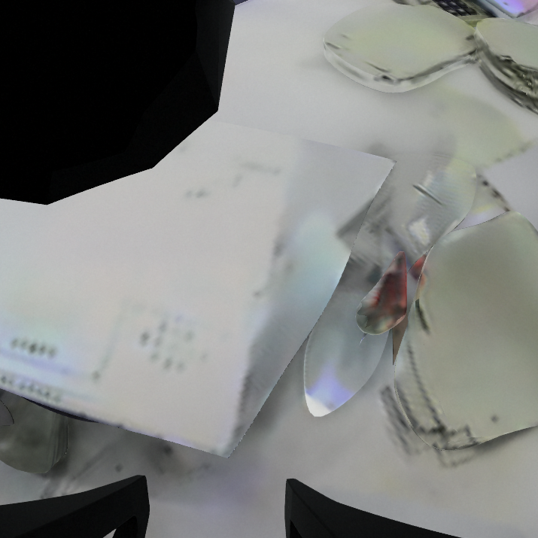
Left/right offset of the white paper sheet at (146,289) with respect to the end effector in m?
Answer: 0.035 to the left
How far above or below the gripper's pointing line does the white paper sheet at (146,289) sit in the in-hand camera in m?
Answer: 0.058 up
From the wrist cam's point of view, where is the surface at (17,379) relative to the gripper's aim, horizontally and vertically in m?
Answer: 0.089 to the left, 0.021 up
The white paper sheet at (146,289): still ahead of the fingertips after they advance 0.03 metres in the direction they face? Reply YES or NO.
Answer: YES
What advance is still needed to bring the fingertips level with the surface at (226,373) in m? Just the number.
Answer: 0.047
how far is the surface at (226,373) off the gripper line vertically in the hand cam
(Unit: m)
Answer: 0.027 up
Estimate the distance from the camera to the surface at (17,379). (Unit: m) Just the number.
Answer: 0.148
